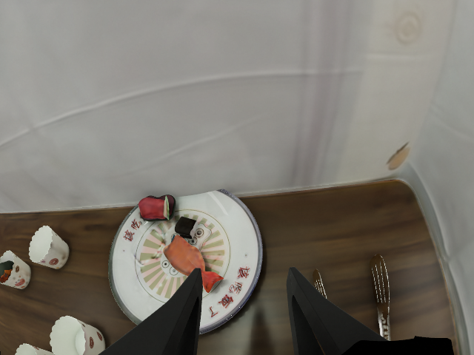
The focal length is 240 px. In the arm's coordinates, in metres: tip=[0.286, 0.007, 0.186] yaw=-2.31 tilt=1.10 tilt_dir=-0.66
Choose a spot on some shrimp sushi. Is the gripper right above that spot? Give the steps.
Shrimp sushi: at (184, 261)
Spot straight below the gripper: (262, 306)
Gap right in the picture ≈ -0.077 m
Gap up in the picture ≈ 0.044 m
Picture right, in the arm's axes = (cos(yaw), sin(yaw)) = (cos(-2.31), sin(-2.31)) = (-0.674, -0.739)
Picture up, in the arm's axes = (-sin(yaw), cos(yaw)) = (0.739, -0.674)
Move = gap right · picture right + gap up · picture up = -0.077 · (-0.674, -0.739) + 0.044 · (0.739, -0.674) = (0.084, 0.027) m
Goal = tip + move = (0.286, 0.007) + (0.084, 0.027) = (0.370, 0.034) m
Length of the move = √(0.084² + 0.027²) = 0.088 m
Lined up (within 0.02 m)? 0.088 ≥ 0.02, so no
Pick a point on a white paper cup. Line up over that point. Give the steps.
White paper cup: at (41, 245)
Spot straight below the gripper: (262, 306)
Gap right in the picture ≈ -0.340 m
Gap up in the picture ≈ 0.060 m
Picture right, in the arm's axes = (cos(yaw), sin(yaw)) = (cos(-2.31), sin(-2.31)) = (-0.674, -0.739)
Picture up, in the arm's axes = (-sin(yaw), cos(yaw)) = (0.739, -0.674)
Move = gap right · picture right + gap up · picture up = -0.340 · (-0.674, -0.739) + 0.060 · (0.739, -0.674) = (0.274, 0.211) m
Goal = tip + move = (0.286, 0.007) + (0.274, 0.211) = (0.560, 0.218) m
Length of the move = √(0.274² + 0.211²) = 0.346 m
Lined up to begin with (within 0.02 m)? 0.346 ≥ 0.02, so no
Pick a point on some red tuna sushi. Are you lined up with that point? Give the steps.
Red tuna sushi: at (149, 206)
Spot straight below the gripper: (262, 306)
Gap right in the picture ≈ -0.131 m
Gap up in the picture ≈ 0.115 m
Picture right, in the arm's axes = (cos(yaw), sin(yaw)) = (cos(-2.31), sin(-2.31)) = (-0.674, -0.739)
Picture up, in the arm's axes = (-sin(yaw), cos(yaw)) = (0.739, -0.674)
Move = gap right · picture right + gap up · picture up = -0.131 · (-0.674, -0.739) + 0.115 · (0.739, -0.674) = (0.173, 0.019) m
Goal = tip + move = (0.286, 0.007) + (0.173, 0.019) = (0.459, 0.026) m
Length of the move = √(0.173² + 0.019²) = 0.174 m
Lined up (within 0.02 m)? 0.174 ≥ 0.02, so no
